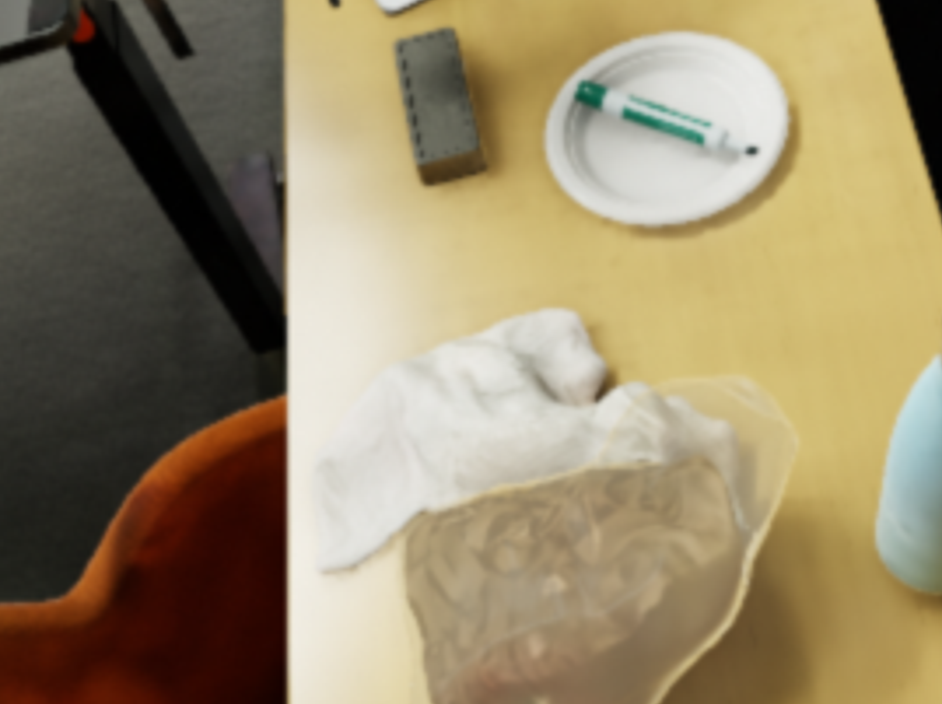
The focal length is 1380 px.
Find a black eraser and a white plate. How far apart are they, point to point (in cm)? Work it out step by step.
Black eraser: pixel (449, 120), depth ≈ 102.7 cm
White plate: pixel (716, 71), depth ≈ 102.0 cm
Difference in the image plane ≈ 19.9 cm
Depth difference = 102.7 - 102.0 = 0.7 cm
Distance = sqrt(difference in the image plane^2 + depth difference^2) = sqrt(19.9^2 + 0.7^2) = 19.9 cm
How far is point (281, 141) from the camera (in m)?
2.090
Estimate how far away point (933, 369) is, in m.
0.644
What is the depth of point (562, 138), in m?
1.011
